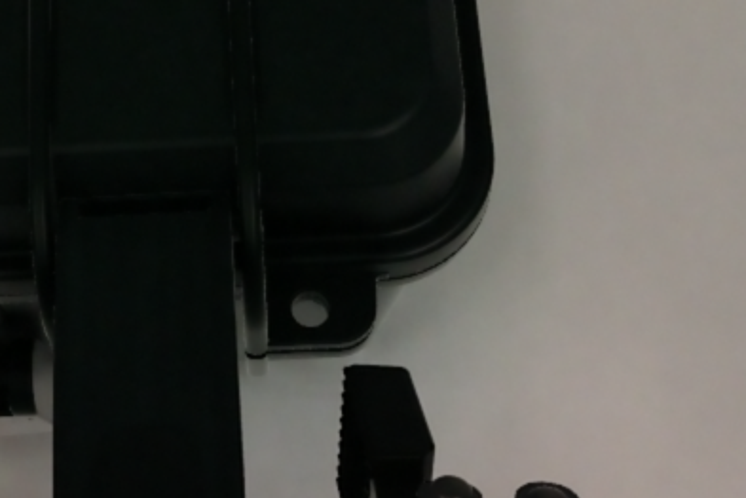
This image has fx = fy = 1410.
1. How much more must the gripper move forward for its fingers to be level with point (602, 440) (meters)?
Point (602, 440) is 0.110 meters ahead.
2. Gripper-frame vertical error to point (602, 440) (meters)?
The gripper's vertical error to point (602, 440), expressed in its own frame, is 0.075 meters down.
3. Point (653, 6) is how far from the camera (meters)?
The depth is 0.344 meters.
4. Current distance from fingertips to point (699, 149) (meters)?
About 0.203 meters straight-line.
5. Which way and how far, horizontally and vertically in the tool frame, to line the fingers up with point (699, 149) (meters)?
It's 0.126 meters to the right and 0.026 meters down in the gripper's frame.
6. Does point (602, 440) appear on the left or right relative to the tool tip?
Going by the photo, right.
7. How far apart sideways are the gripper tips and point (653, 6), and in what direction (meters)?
That's 0.120 meters to the right.
